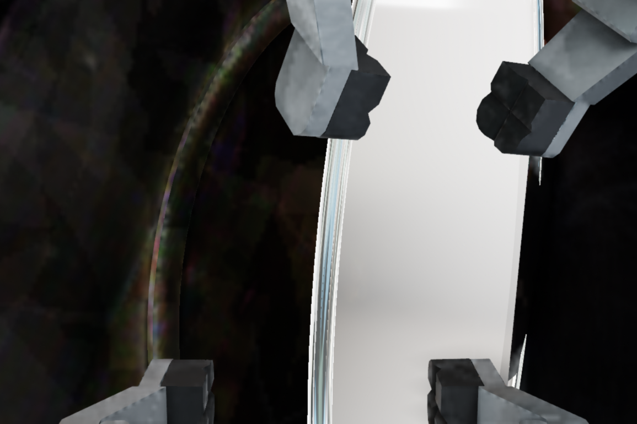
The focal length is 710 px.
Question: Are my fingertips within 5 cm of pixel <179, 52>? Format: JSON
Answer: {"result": false}

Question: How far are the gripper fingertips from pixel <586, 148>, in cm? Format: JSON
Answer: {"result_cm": 39}

